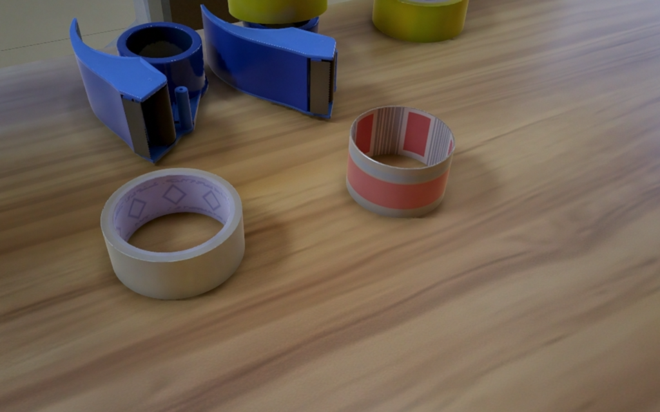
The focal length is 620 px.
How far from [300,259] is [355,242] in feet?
0.14

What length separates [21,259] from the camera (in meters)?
0.42

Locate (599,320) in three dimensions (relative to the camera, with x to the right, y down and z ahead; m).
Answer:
(0.174, 0.074, 0.402)

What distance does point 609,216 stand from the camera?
18.72 inches

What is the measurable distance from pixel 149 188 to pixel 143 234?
34 mm

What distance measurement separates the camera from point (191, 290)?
1.305 feet

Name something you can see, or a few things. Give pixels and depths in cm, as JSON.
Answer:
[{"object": "white tape roll", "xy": [143, 202], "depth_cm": 43.7}, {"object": "blue tape dispenser", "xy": [269, 62], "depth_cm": 53.6}, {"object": "red striped tape roll", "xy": [408, 138], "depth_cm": 50.7}]

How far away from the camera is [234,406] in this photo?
348mm

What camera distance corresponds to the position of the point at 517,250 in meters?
0.45

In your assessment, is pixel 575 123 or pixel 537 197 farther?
pixel 575 123

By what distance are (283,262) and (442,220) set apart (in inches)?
4.93

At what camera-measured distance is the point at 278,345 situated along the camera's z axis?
0.38 metres

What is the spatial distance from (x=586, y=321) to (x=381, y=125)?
0.21m

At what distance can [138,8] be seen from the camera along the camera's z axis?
119.1 cm

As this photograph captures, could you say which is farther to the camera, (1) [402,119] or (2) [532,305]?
(1) [402,119]

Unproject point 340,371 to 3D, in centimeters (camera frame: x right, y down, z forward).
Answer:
(0.6, 9.8, 36.7)

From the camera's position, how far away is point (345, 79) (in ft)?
1.99

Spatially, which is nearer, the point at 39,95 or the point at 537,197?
the point at 537,197
